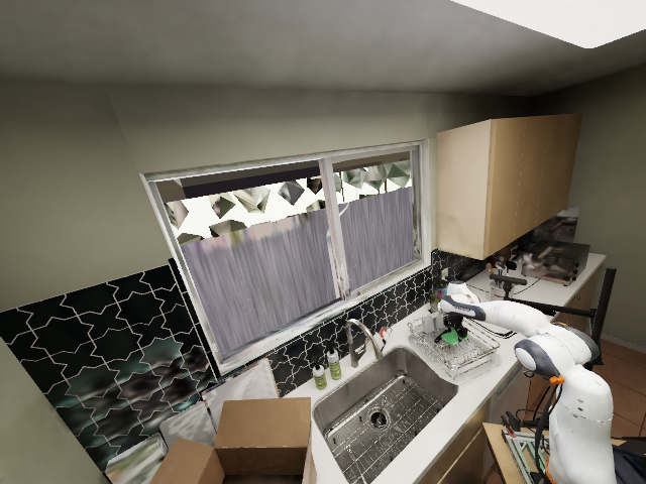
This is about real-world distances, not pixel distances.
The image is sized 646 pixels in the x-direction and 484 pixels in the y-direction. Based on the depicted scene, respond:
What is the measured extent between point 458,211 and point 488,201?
0.594 feet

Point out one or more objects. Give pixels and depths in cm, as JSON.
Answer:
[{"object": "toaster oven", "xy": [566, 267], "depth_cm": 168.5}, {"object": "curved faucet spout", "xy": [371, 338], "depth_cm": 110.3}, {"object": "drain tray", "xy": [477, 370], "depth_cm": 119.3}]

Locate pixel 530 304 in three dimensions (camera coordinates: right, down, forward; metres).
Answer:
(1.158, 0.347, 1.213)

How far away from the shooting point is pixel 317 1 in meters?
0.500

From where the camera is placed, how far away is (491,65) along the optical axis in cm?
108.8

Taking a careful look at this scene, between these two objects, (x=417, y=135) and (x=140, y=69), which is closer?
(x=140, y=69)

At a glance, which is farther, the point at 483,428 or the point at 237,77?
the point at 483,428

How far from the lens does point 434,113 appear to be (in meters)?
1.458

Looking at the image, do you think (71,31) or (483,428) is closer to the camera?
(71,31)

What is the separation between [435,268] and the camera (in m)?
1.786

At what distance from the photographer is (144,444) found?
0.894 m

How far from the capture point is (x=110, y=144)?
711 millimetres

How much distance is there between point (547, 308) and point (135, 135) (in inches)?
79.91

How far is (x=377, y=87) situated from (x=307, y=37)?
0.630 meters

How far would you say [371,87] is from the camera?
110.9 centimetres

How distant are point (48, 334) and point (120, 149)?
2.142 ft

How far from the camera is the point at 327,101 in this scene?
106.2 cm

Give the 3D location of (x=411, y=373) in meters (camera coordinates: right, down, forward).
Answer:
(0.589, 0.879, 1.449)
